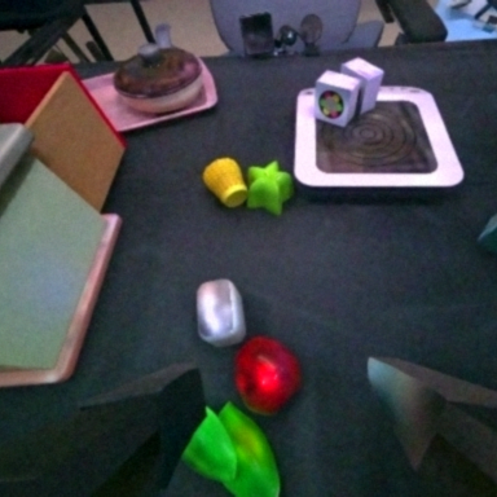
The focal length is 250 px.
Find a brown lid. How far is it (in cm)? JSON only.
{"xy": [139, 70], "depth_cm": 31.6}
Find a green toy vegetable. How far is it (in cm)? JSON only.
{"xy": [260, 458], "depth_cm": 15.1}
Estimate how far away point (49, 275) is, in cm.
18.1
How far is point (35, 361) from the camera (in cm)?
16.7
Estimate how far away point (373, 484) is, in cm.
15.0
